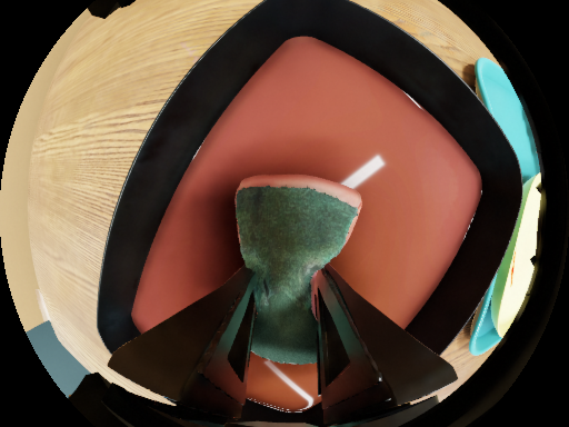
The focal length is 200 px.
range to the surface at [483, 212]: 8cm
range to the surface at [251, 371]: 11cm
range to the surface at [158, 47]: 10cm
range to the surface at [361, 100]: 9cm
